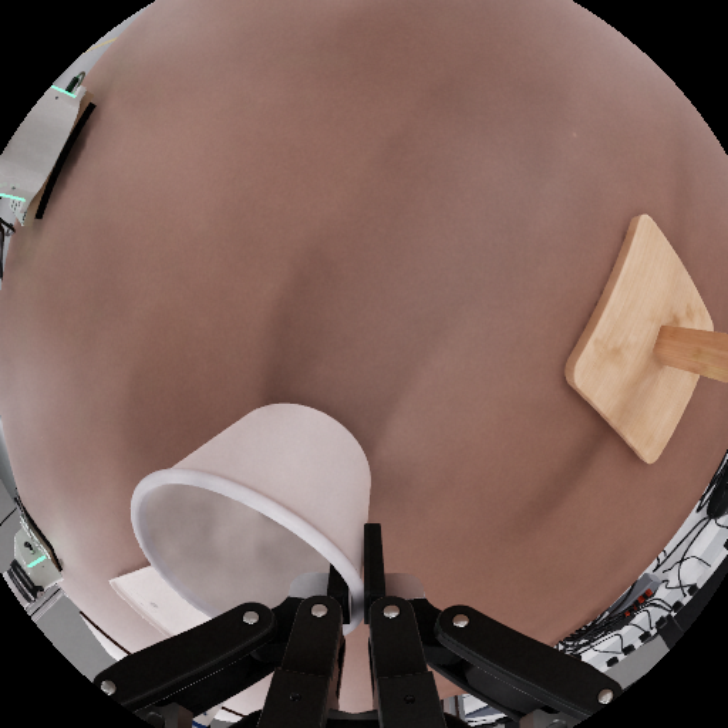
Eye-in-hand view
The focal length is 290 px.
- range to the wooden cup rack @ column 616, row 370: 15.0 centimeters.
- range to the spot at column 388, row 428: 18.4 centimeters.
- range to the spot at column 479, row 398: 17.6 centimeters.
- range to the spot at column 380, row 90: 14.3 centimeters.
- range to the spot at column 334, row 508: 8.7 centimeters.
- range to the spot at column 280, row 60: 14.0 centimeters.
